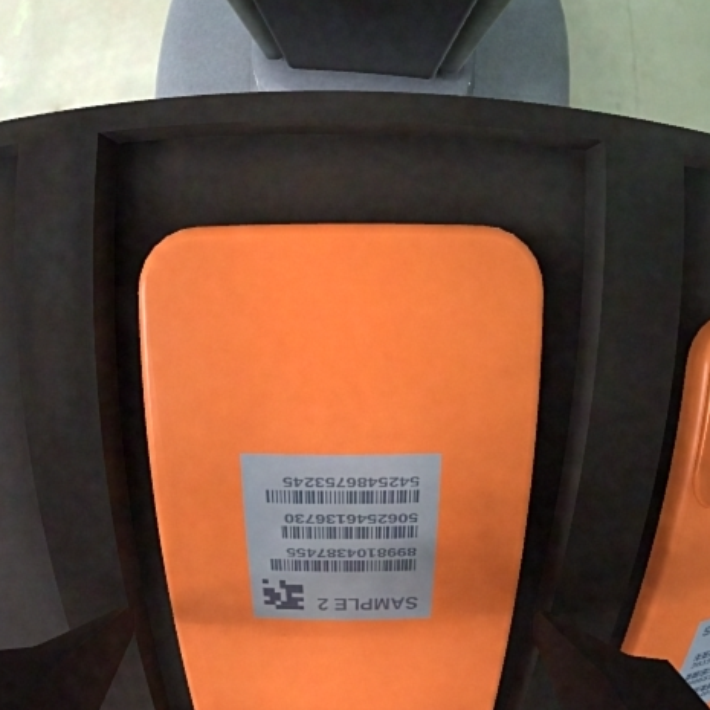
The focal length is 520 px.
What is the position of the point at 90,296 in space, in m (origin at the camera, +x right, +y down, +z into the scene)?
(-0.051, -0.011, 0.090)

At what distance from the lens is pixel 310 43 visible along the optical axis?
0.384m

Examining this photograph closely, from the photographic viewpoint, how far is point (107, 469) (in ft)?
0.320

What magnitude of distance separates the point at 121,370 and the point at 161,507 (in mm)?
30

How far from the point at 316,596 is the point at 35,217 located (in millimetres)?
97

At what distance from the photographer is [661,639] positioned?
0.106 m

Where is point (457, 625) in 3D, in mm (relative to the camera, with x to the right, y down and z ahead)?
(23, 60, 103)

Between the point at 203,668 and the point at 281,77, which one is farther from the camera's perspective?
the point at 281,77

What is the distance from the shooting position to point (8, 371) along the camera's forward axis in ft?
0.336

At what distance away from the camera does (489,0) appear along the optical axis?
279mm

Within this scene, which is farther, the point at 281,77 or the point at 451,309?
the point at 281,77

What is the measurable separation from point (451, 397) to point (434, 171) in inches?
1.73

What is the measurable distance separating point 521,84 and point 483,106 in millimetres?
567

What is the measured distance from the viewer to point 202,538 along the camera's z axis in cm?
9.8

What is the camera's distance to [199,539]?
98mm

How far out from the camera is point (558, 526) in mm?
106

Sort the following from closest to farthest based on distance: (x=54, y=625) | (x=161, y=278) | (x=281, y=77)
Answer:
1. (x=161, y=278)
2. (x=54, y=625)
3. (x=281, y=77)
